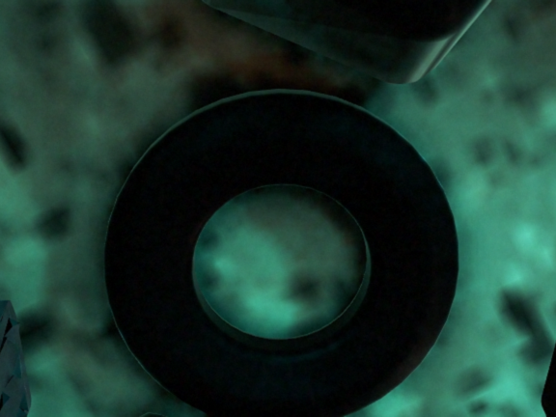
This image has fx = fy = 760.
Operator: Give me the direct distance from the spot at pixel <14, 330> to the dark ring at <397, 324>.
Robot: 6.2 centimetres
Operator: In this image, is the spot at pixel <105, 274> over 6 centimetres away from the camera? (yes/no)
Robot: yes
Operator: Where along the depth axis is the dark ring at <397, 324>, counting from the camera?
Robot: 12.7 centimetres
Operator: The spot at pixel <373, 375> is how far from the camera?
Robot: 12.9 centimetres
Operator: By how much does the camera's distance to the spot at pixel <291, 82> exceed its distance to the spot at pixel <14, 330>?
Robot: 2.6 centimetres
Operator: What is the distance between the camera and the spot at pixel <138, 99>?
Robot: 12.6 centimetres
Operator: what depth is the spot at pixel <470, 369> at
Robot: 14.2 centimetres
